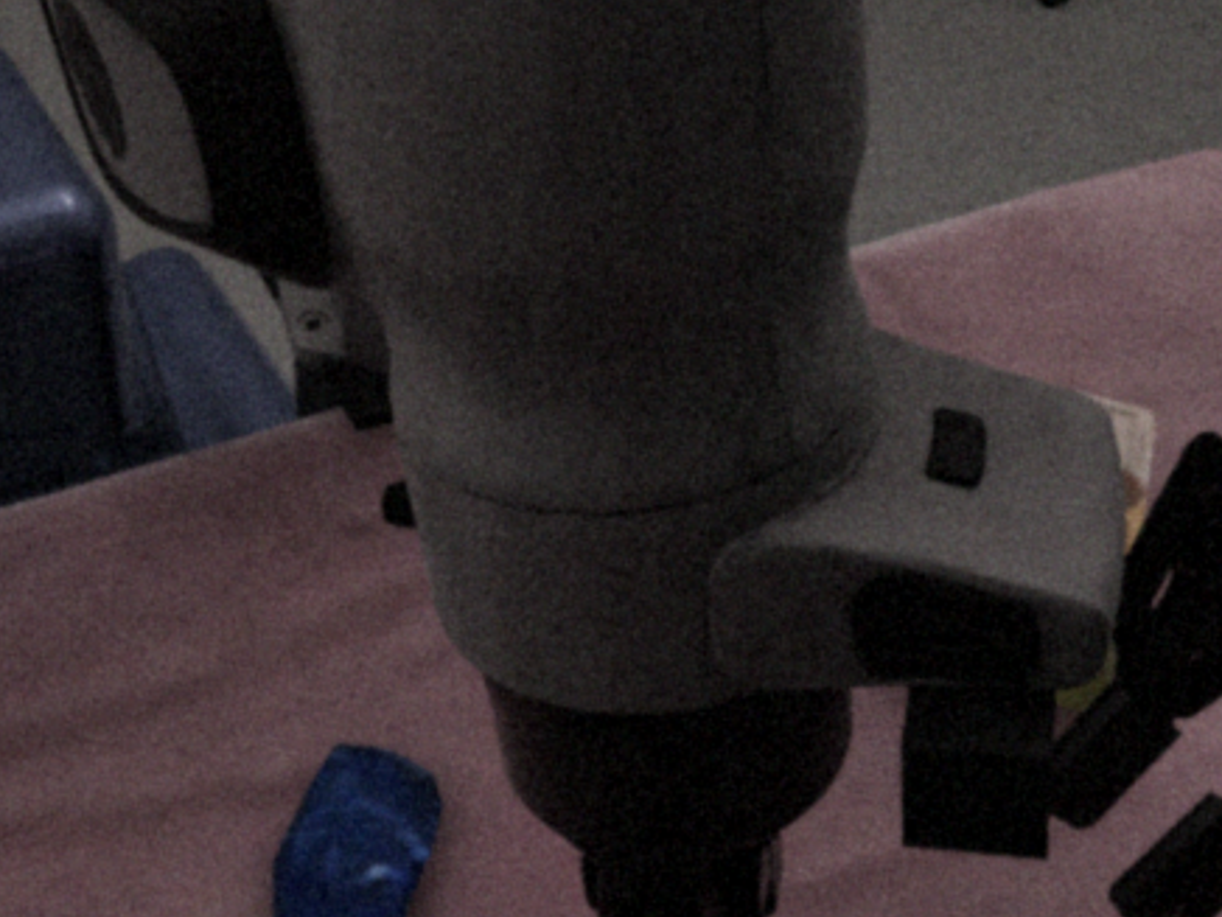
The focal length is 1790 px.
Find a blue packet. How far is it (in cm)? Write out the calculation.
Pixel: (343, 834)
Edges: (274, 858), (411, 898)
Apparent size = sqrt((411 - 274)^2 + (898 - 858)^2) = 143 px
Physical size ≈ 5.3 cm
Depth = focal length * physical size / apparent size = 1790 * 5.3 / 143 = 66.3 cm
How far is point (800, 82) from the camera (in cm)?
25.9
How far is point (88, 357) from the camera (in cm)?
96.9
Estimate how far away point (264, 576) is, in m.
0.78
